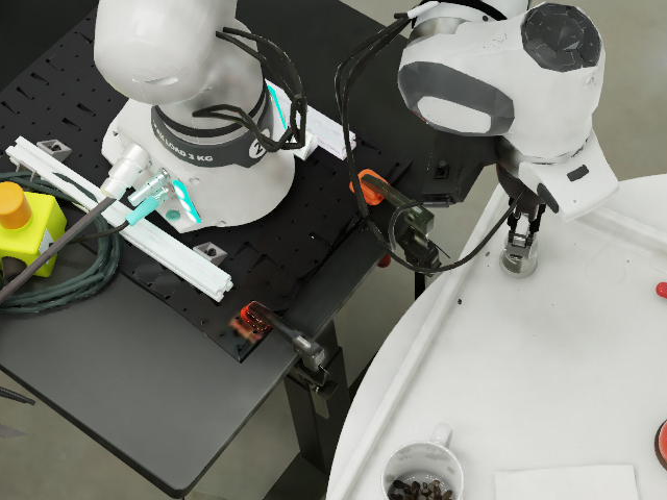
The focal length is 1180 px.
<question>please estimate depth for the coiled cable at [116, 259]
Answer in a sentence.</question>
<answer>In this image, the depth of the coiled cable at [116, 259] is roughly 1.3m.</answer>
<question>What is the direct line distance between point [1, 491] and the coiled cable at [116, 259]? Answer in a sentence.</question>
<answer>From point [1, 491] to the coiled cable at [116, 259] it is 0.9m.</answer>
<question>how far behind point [526, 478], depth-wise, is point [1, 491]? Answer in a sentence.</question>
<answer>Along the optical axis, point [1, 491] is offset behind point [526, 478] by 0.8m.</answer>
<question>How far off is point [256, 219] from whoever took this picture? Answer in a sentence.</question>
<answer>Judging by eye, point [256, 219] is 1.3m from the camera.</answer>
